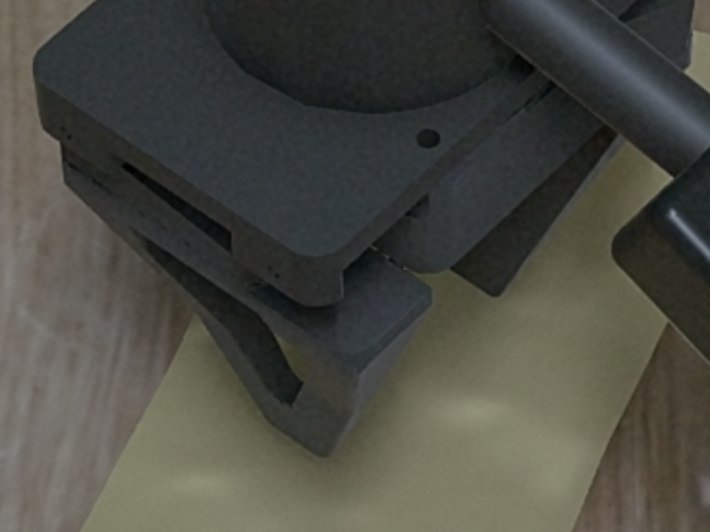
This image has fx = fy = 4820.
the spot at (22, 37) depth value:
931 mm
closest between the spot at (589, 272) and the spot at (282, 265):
the spot at (282, 265)
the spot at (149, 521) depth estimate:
854 mm
